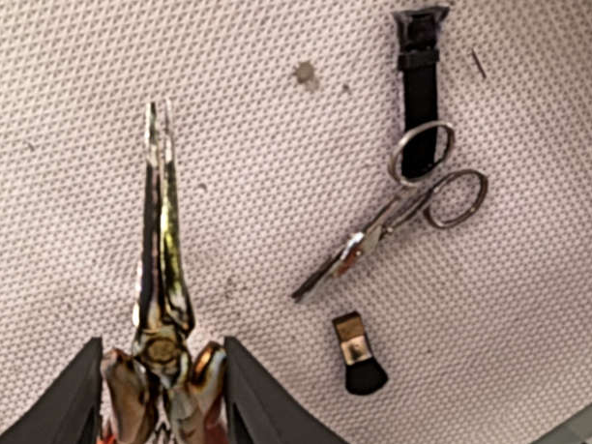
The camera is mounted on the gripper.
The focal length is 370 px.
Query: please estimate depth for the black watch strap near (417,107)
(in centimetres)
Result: 15.1 cm
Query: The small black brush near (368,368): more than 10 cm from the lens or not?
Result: yep
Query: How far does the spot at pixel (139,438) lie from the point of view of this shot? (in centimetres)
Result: 9.4 cm
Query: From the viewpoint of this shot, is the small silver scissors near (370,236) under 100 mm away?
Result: nope
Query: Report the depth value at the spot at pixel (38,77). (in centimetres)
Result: 9.8 cm
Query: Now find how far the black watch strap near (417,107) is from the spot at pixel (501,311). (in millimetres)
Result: 107 mm
